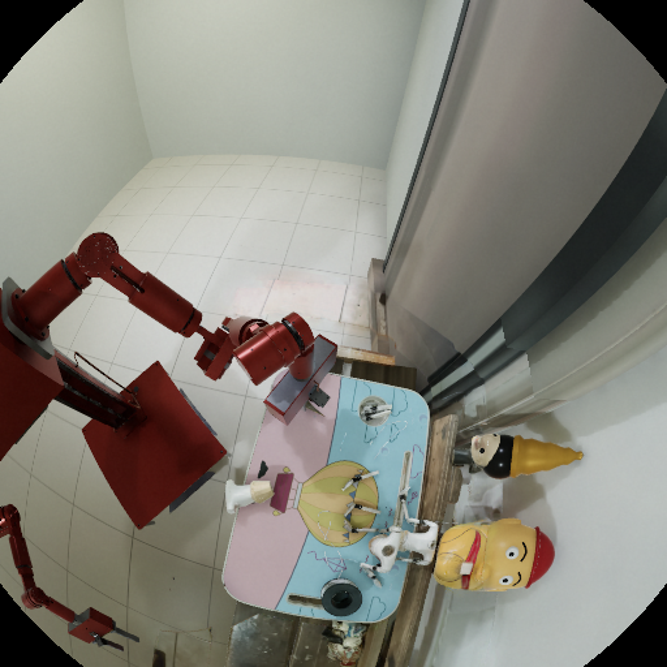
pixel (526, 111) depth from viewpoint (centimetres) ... 37.6
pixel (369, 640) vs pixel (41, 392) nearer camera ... pixel (41, 392)
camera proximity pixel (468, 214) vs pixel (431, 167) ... pixel (468, 214)
